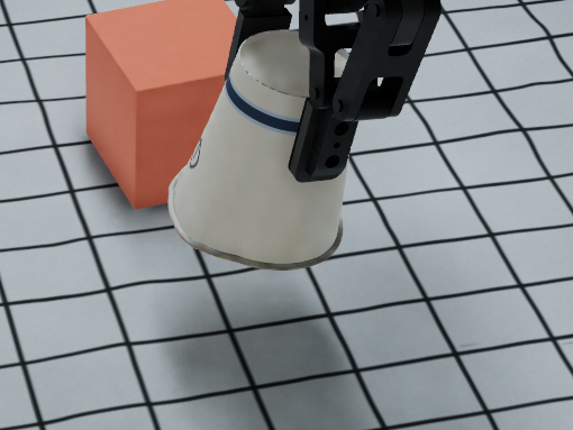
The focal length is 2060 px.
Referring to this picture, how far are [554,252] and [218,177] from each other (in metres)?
0.20

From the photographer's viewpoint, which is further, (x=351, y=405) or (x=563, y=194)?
(x=563, y=194)

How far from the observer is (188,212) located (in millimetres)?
862

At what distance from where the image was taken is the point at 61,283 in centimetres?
93.0

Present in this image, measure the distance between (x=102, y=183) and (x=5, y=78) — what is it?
3.85 inches

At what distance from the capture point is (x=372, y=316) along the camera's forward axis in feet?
3.04

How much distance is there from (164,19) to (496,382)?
23.4 centimetres

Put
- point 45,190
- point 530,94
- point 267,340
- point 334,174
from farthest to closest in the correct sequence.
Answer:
1. point 530,94
2. point 45,190
3. point 267,340
4. point 334,174

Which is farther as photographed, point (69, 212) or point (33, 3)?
point (33, 3)

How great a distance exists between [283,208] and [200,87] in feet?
0.39

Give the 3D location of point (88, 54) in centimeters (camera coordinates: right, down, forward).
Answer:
(-9.4, -7.6, 98.1)

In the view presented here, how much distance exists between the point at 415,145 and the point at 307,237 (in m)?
0.18

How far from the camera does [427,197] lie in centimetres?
99.7

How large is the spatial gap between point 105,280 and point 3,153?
0.343ft

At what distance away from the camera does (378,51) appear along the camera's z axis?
76.5cm

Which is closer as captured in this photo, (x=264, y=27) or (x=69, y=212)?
(x=264, y=27)

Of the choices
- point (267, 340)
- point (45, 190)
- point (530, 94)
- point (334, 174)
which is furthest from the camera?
point (530, 94)

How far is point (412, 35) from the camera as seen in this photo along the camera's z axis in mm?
766

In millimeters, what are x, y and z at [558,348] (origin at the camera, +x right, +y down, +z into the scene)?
(121, 60, 921)

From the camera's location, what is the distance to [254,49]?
848 millimetres

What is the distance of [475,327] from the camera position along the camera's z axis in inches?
36.51

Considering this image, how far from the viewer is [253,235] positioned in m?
0.85

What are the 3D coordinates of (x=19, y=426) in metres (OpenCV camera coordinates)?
(-0.111, 0.088, 0.859)
